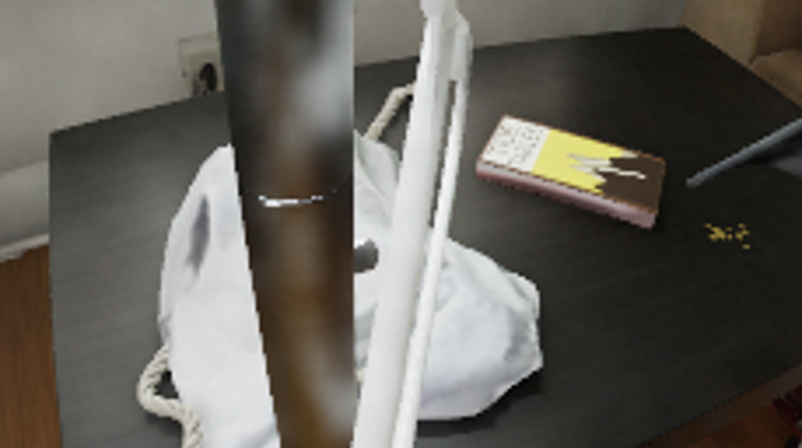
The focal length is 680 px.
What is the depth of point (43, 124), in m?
1.117
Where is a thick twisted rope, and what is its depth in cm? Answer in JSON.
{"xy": [169, 407], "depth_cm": 42.4}
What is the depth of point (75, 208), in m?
0.594
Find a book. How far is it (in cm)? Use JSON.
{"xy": [544, 162], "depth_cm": 61.8}
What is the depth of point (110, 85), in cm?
112.6
